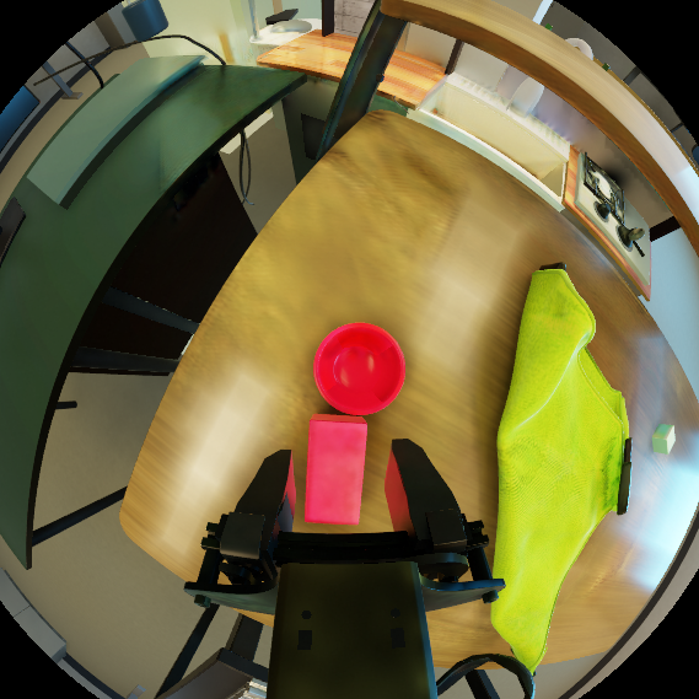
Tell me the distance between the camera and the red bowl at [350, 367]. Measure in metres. 0.169 m
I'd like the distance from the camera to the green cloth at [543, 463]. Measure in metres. 0.162 m
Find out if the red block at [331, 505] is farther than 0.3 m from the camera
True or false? false
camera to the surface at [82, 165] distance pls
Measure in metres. 0.239 m
